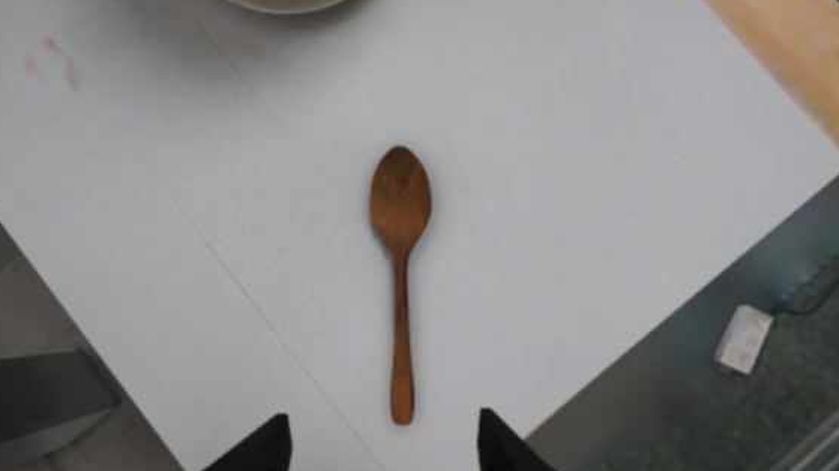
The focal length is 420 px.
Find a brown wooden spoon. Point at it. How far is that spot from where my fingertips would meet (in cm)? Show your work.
Where the fingertips would meet: pixel (383, 428), depth ≈ 12.3 cm
Brown wooden spoon: pixel (393, 209), depth ≈ 29.5 cm
Ahead = object depth - fingertip depth = 29.5 - 12.3 = 17.2 cm
Right of the fingertips ≈ -0.3 cm
Down from the fingertips ≈ -9.4 cm
Straight-line distance = √(ahead² + right² + down²) = √(17.2² + (-0.3)² + (-9.4)²) = 19.6 cm
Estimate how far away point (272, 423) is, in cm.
11.2
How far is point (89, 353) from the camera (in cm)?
71.1
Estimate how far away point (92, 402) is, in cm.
65.2
